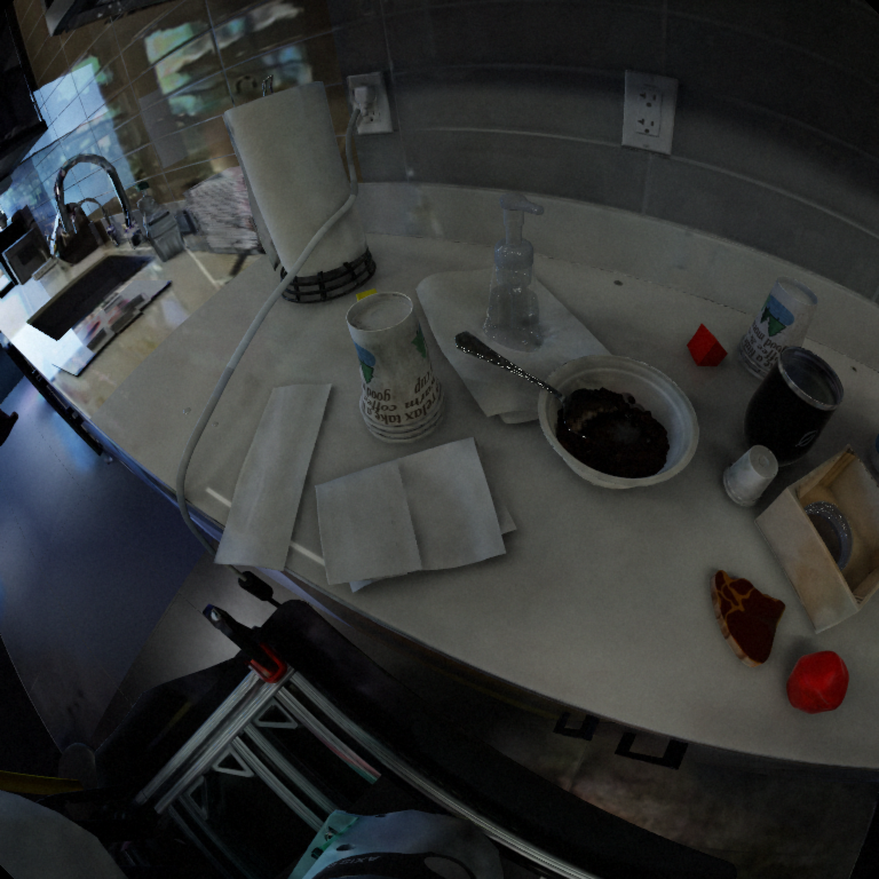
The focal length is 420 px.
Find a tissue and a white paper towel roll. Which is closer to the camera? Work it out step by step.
Tissue: at (418, 500), depth: about 37.6 cm
White paper towel roll: at (303, 165), depth: about 45.6 cm
Compare the depths: 37.6 < 45.6
Answer: tissue
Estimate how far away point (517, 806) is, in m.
0.283
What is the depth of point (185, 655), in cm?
108.7
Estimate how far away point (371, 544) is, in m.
0.344
